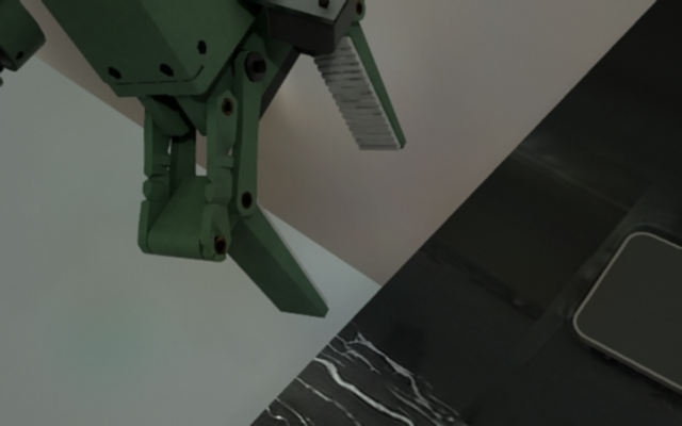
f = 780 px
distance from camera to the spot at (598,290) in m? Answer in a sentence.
The camera is 0.413 metres from the spot at (598,290).
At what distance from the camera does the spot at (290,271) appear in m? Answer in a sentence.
It's about 0.302 metres away.
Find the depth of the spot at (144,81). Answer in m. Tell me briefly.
Maybe 0.250 metres.
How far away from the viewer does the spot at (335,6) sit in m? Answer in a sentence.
Its depth is about 0.246 metres.
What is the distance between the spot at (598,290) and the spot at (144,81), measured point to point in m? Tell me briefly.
About 0.270 metres apart.
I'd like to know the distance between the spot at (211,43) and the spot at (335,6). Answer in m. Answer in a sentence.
I get 0.040 metres.
